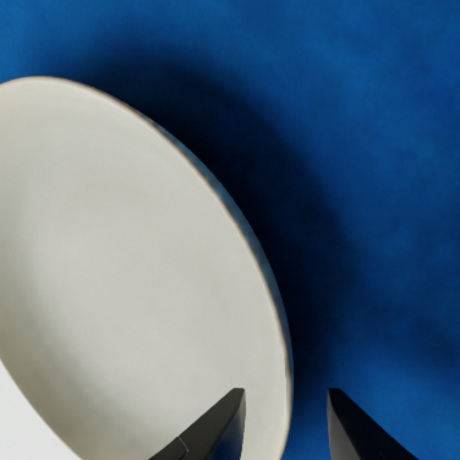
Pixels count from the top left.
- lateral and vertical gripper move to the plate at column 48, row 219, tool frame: left 123 mm and up 30 mm
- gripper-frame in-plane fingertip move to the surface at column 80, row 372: left 121 mm and down 61 mm
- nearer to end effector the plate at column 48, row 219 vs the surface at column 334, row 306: the surface at column 334, row 306
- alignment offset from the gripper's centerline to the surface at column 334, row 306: right 18 mm and up 20 mm
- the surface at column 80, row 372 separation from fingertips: 163 mm
